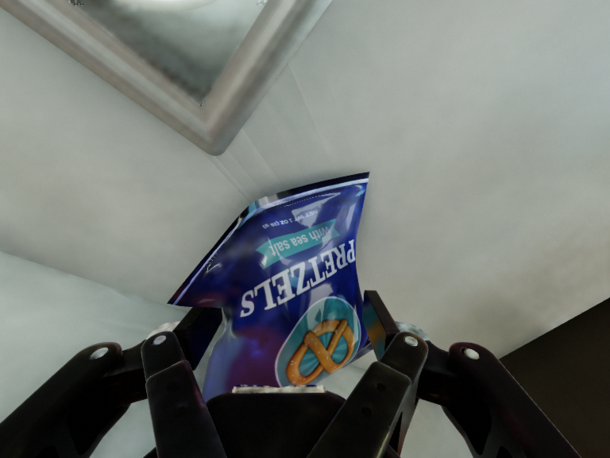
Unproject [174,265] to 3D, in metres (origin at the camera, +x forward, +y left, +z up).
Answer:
(0.156, 0.092, -0.026)

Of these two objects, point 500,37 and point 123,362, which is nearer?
point 123,362

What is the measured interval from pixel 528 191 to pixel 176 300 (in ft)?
0.855

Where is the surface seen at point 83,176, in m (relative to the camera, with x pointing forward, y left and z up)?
(0.116, 0.116, 0.028)

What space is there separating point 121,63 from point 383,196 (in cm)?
15.5

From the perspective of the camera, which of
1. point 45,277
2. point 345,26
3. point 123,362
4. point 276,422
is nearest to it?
point 276,422

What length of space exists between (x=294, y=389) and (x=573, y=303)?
45.1 cm

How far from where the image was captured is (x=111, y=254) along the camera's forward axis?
0.142 metres

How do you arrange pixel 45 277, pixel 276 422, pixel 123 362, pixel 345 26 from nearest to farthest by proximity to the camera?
pixel 276 422, pixel 123 362, pixel 345 26, pixel 45 277

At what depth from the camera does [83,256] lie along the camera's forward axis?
14.0 centimetres

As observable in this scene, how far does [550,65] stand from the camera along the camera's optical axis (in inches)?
5.13

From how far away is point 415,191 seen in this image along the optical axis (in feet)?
0.525

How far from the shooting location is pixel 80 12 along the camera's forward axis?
0.279 feet

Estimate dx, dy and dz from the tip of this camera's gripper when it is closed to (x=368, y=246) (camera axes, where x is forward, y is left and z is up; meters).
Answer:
(0.034, -0.060, 0.028)

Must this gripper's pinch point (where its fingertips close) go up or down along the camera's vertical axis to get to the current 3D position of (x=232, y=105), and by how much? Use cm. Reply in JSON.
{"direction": "up", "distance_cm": 10.2}

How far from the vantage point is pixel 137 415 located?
4.72 inches

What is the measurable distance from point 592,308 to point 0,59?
62.7 centimetres

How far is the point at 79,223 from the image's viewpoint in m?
0.128

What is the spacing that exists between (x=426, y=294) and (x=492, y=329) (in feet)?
0.549

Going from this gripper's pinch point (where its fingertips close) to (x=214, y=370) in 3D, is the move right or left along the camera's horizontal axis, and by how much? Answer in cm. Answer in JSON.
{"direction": "left", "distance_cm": 4.4}

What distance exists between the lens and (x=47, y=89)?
96mm

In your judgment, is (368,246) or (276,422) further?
(368,246)

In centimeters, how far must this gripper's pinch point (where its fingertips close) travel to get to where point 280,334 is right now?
3.6

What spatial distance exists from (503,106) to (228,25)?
0.536 ft

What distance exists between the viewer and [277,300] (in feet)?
0.357

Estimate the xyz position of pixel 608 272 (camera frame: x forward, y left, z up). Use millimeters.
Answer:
(281, -385, -55)

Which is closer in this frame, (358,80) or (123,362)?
(123,362)
